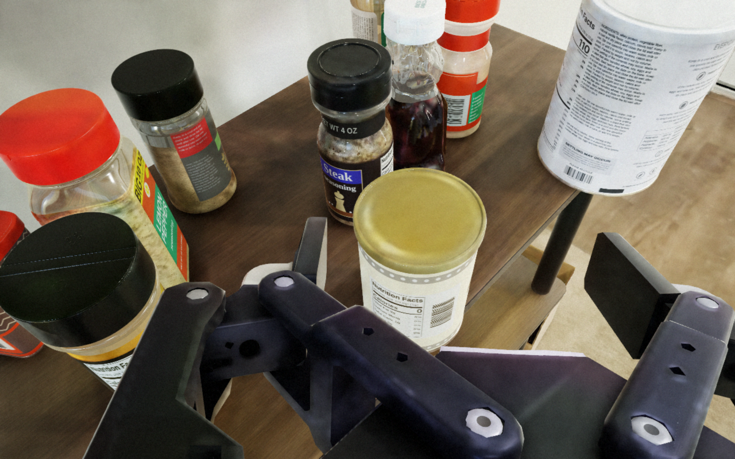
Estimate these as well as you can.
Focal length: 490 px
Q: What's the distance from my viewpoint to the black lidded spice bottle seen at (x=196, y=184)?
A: 0.376 meters
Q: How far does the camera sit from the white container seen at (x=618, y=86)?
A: 0.325 meters
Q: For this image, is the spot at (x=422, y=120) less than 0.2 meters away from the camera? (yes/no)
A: no
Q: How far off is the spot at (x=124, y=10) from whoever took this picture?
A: 0.461 meters
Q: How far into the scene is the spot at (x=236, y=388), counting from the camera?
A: 0.306 meters
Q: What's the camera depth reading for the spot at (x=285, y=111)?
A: 0.483 meters
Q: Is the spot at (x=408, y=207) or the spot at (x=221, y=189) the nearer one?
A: the spot at (x=408, y=207)
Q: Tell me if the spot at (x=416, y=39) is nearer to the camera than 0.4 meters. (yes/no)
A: yes
